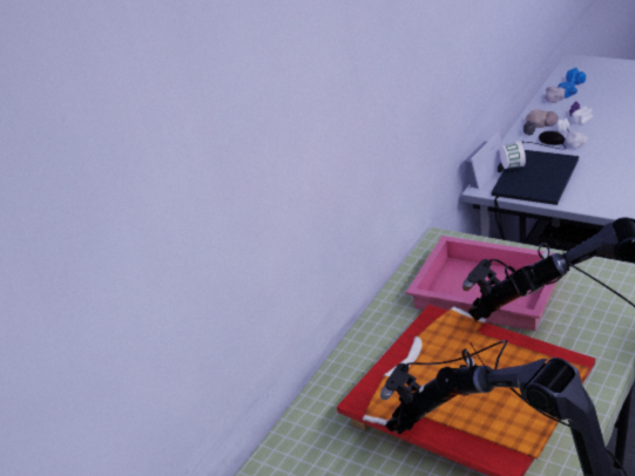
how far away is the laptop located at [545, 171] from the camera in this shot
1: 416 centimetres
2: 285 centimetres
2
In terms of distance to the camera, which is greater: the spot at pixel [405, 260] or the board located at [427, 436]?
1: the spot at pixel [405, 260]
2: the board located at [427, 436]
1
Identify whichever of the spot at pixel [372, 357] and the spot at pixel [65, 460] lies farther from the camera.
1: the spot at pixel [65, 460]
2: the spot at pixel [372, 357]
2
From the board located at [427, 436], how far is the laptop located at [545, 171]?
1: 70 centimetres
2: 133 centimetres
2
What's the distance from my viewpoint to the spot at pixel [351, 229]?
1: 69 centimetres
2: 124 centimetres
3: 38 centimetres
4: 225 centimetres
4
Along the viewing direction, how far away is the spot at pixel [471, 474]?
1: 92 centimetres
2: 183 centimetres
2
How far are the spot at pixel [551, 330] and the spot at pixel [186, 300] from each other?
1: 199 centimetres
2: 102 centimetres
2
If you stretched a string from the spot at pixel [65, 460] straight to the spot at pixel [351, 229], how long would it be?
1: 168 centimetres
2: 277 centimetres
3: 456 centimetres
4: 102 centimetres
4
